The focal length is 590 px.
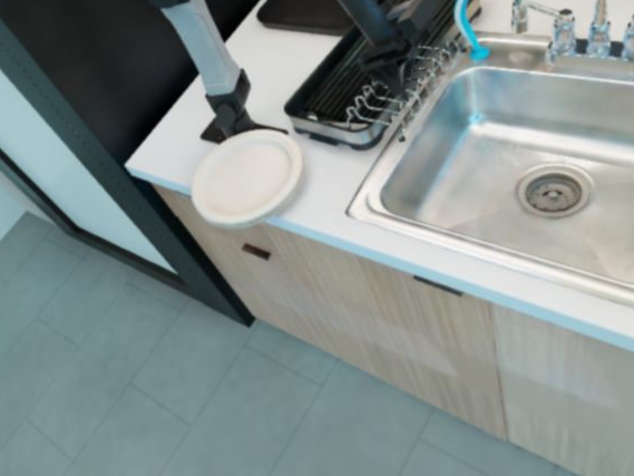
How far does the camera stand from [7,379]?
2115 millimetres

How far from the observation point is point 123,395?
6.357 ft

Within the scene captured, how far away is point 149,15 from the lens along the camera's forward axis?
1.26m

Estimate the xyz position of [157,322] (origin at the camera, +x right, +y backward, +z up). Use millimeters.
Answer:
(-580, -2074, -307)

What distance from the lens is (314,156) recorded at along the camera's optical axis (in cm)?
110.6

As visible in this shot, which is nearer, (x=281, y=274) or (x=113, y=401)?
(x=281, y=274)

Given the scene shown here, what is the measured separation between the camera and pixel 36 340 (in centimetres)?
218.7

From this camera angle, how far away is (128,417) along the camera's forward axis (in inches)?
74.13

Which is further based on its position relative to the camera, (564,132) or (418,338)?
(418,338)

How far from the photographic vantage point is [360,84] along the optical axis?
3.732 feet

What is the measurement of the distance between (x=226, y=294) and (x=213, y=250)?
1.073 feet

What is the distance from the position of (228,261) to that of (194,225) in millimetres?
147

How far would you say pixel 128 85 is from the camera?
4.142 ft

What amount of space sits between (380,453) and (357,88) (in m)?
0.99

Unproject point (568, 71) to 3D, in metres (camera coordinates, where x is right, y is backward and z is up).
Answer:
(0.409, -1.046, 0.276)

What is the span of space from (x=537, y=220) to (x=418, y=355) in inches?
15.80

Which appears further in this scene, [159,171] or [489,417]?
[489,417]
